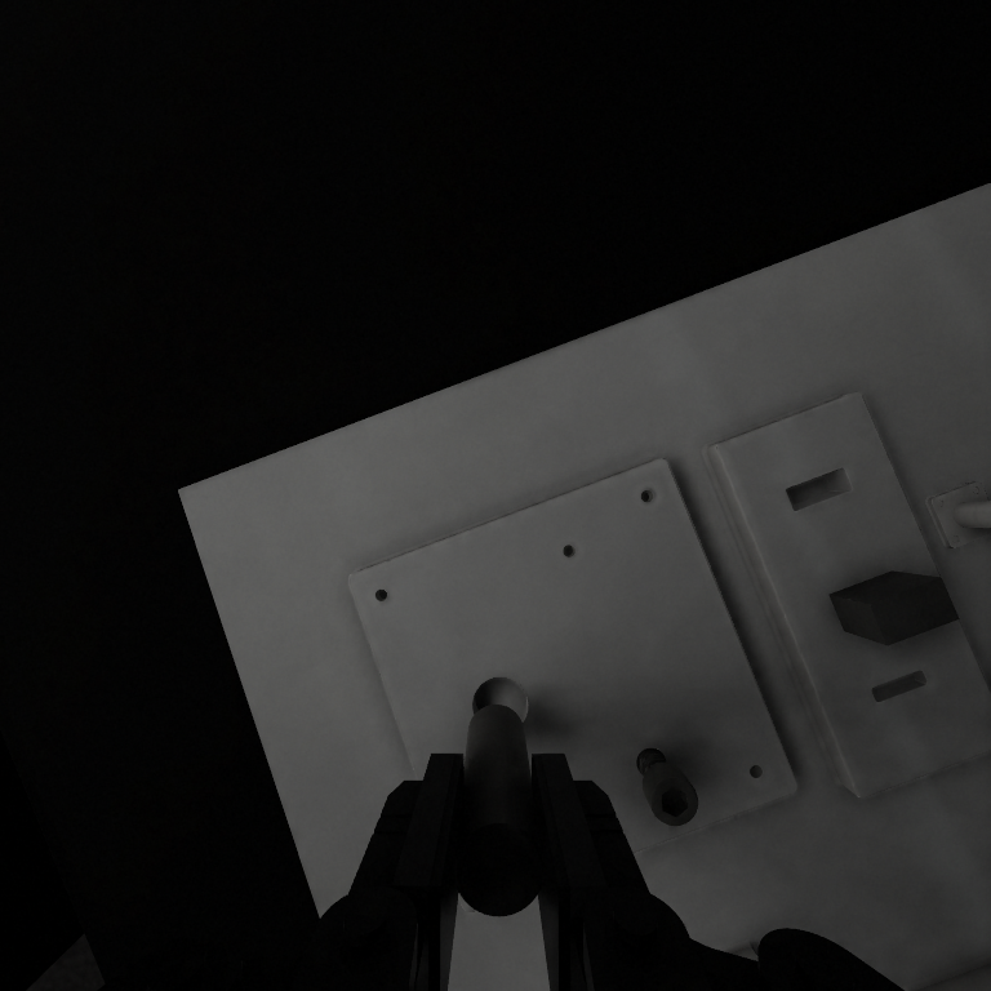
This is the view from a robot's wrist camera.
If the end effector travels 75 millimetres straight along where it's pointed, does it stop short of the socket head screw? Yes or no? No.
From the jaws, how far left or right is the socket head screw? 48 millimetres right.
